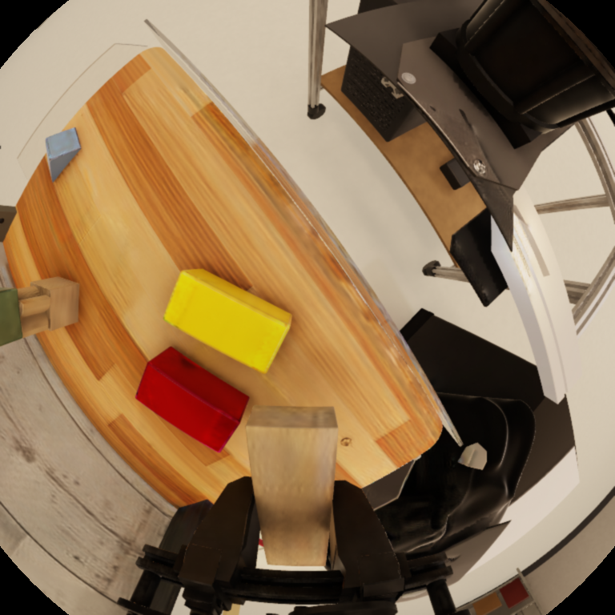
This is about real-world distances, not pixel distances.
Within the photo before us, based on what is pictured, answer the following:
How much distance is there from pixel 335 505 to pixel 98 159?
245mm

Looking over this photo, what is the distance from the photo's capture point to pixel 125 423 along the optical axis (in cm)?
16.7

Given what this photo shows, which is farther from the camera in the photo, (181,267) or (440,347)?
(440,347)

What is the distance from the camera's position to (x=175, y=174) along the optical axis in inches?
5.36

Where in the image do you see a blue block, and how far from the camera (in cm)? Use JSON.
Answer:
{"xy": [56, 144], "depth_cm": 11.2}

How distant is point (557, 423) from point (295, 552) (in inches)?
15.57

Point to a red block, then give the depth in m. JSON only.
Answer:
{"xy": [171, 375], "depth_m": 0.129}

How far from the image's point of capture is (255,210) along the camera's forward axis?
0.14 m

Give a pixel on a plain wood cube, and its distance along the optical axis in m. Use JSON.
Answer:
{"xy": [58, 291], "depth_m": 0.125}

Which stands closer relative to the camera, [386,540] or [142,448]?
[386,540]

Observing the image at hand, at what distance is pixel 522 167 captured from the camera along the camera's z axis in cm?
11.5

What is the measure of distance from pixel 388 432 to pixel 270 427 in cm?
12.5

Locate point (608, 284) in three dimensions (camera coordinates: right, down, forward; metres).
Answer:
(0.350, -0.026, 0.167)

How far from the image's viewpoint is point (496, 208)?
0.12 meters

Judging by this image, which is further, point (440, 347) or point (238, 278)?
point (440, 347)

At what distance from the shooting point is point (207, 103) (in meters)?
0.13

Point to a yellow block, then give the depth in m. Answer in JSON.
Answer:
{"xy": [240, 339], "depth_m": 0.123}

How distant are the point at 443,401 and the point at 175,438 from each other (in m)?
0.36

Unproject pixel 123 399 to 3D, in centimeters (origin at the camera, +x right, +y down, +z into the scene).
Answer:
(-14.0, 7.1, 16.3)

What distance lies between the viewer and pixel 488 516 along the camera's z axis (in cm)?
20.1

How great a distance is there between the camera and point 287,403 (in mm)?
162
